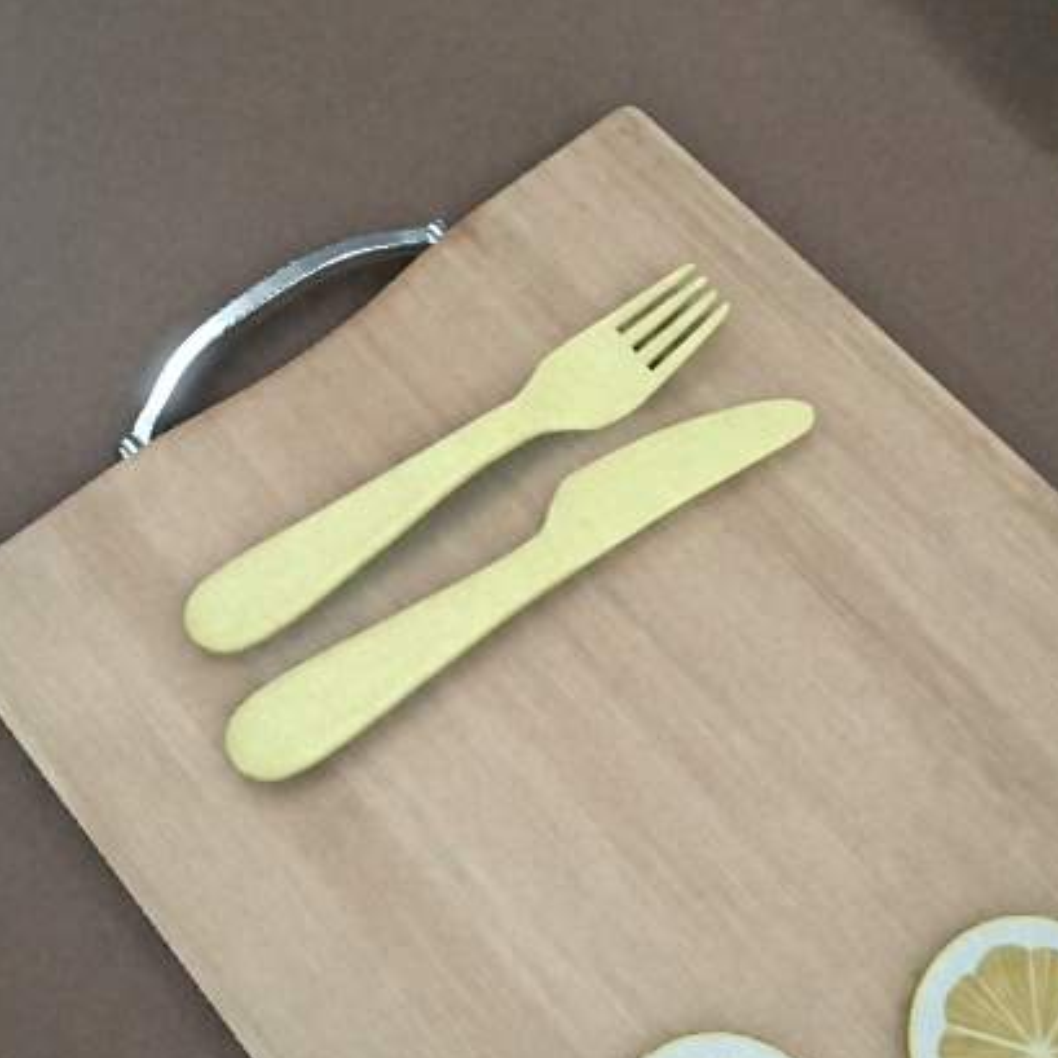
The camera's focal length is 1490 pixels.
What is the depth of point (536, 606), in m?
0.371
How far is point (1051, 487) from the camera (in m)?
0.388
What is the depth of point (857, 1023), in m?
0.332
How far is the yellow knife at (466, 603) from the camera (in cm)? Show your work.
True size ~ 16.3 cm
Opposite edges: (232, 762), (765, 401)
Size in pixels = sqrt((765 - 232)**2 + (762 - 401)**2) = 644 px
Depth = focal length * true size / size in pixels = 1490 * 16.3 / 644 = 37.7 cm
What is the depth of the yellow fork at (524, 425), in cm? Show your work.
True size ~ 15.9 cm
Opposite edges: (194, 641), (713, 302)
Size in pixels = sqrt((713 - 194)**2 + (641 - 302)**2) = 620 px
Depth = focal length * true size / size in pixels = 1490 * 15.9 / 620 = 38.2 cm
